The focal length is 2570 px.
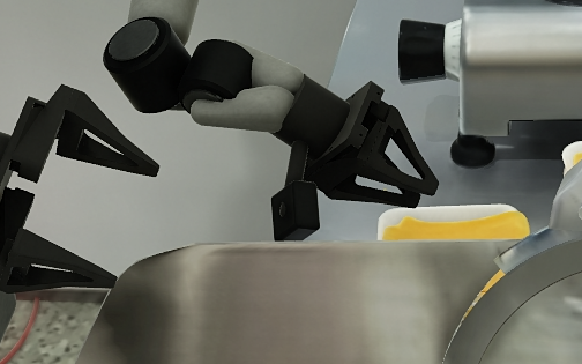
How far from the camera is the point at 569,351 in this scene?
184.3cm

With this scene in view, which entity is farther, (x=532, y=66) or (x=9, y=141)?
(x=532, y=66)

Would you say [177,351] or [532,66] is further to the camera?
[532,66]

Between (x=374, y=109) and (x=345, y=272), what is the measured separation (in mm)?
291

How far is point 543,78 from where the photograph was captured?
242.4cm

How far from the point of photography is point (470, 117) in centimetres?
246.5

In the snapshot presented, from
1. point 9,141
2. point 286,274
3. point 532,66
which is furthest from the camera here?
point 532,66

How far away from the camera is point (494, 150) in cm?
249.4

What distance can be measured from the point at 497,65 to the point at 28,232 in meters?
0.803

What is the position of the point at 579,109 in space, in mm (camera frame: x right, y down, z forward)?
(274, -69, 2442)

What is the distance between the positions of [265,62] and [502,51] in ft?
1.208

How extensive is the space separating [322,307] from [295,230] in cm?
20.4

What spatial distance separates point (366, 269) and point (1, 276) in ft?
0.904

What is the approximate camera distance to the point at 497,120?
2.464 meters

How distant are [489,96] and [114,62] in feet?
1.503

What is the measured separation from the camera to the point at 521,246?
6.006 ft

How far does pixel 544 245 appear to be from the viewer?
71.90 inches

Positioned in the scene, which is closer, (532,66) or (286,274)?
(286,274)

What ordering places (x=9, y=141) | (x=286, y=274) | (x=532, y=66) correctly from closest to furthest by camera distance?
(x=9, y=141) → (x=286, y=274) → (x=532, y=66)

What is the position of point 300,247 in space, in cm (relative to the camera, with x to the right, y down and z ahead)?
(0.7, 4.8, 187.4)

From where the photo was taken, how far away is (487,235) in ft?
7.577

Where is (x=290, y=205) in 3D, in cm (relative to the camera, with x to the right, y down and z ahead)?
(0.0, 1.9, 208.1)

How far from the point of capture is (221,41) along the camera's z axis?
2.132m
